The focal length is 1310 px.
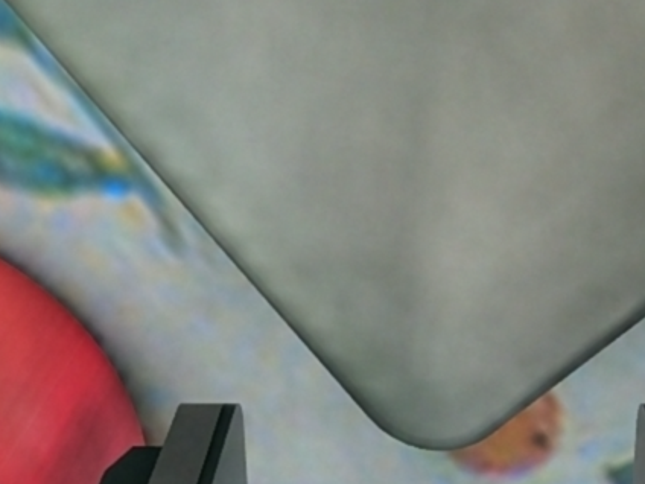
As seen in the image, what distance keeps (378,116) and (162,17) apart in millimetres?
28

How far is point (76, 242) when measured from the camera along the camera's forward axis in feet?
0.774

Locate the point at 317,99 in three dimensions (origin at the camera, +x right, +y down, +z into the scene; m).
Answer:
(-0.001, -0.016, 0.150)

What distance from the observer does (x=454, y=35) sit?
14.2 cm

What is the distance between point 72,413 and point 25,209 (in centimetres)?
3.6

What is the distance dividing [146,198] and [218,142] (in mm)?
75

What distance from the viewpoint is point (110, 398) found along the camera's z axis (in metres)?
0.242

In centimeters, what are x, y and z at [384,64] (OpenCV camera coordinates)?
(0.7, -2.0, 14.6)

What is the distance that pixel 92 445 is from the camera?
0.232 m

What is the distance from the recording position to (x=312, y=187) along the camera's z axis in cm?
15.3

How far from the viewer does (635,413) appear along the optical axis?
9.19 inches

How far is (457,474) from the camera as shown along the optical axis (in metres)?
0.244

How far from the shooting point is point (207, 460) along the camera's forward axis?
0.468 ft

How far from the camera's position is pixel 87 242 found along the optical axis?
9.27 inches

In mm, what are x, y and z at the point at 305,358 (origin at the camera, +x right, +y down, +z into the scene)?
(-3, 21, 240)
